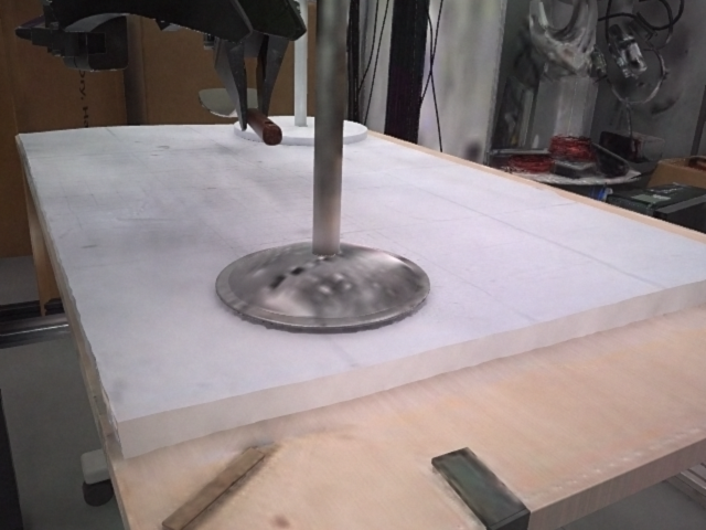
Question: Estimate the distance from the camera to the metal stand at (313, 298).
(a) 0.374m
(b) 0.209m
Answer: a

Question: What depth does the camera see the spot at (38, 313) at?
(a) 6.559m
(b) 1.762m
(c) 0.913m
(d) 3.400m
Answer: b

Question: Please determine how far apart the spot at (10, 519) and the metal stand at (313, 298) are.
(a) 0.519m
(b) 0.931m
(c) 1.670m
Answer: b

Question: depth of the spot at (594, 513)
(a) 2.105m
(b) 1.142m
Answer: b

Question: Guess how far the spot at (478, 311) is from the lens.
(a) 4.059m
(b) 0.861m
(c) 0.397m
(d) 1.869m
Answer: c

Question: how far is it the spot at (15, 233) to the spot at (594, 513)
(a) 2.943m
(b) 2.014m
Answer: b

